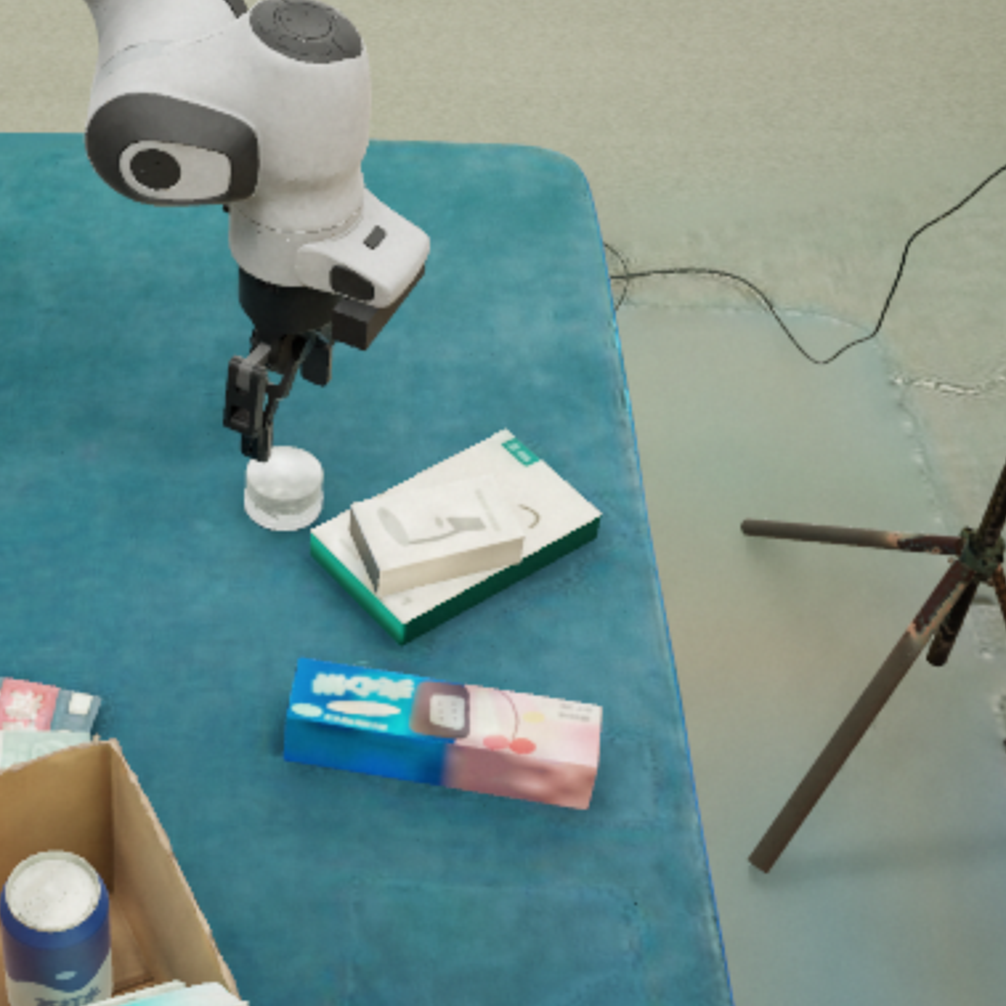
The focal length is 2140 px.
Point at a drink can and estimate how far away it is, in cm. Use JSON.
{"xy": [54, 954], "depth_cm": 122.5}
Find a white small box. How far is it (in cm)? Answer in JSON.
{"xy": [481, 540], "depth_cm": 151.8}
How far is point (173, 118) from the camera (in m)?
1.309
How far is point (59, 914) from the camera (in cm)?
122.7
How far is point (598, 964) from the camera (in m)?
1.344
